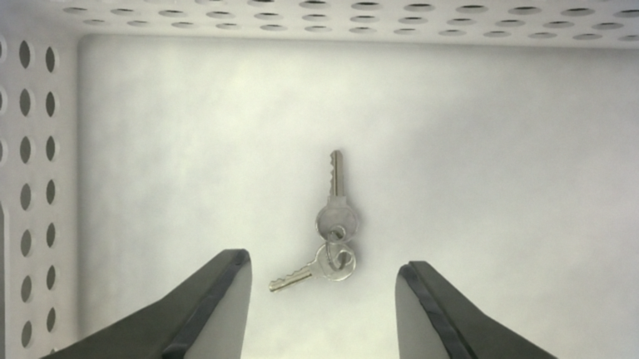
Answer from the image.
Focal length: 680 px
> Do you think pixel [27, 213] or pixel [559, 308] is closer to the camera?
pixel [27, 213]
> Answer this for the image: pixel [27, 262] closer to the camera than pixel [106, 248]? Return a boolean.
true
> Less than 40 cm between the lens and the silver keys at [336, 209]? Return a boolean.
true
